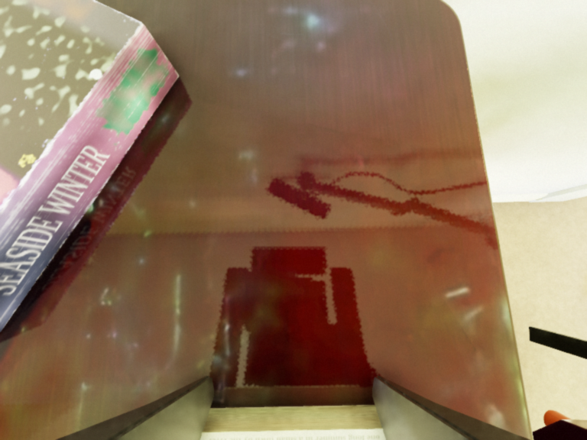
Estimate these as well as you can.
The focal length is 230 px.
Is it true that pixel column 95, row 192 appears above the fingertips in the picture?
Yes.

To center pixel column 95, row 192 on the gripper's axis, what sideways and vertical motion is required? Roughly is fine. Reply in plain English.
To center pixel column 95, row 192 on the tool axis, the gripper moves 10 centimeters left and 8 centimeters up.

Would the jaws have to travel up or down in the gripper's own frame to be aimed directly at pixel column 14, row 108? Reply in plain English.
In the tool frame, pointing straight at pixel column 14, row 108 requires the gripper to move up.

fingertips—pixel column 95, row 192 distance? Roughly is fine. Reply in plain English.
roughly 14 centimeters

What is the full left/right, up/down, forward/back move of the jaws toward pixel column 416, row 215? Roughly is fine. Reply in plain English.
Should be 7 centimeters right, 7 centimeters up and 5 centimeters forward.

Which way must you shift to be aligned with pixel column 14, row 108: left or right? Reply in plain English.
Confirmed: left.

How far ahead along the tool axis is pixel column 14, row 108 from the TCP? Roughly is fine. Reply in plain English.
Still 4 centimeters.

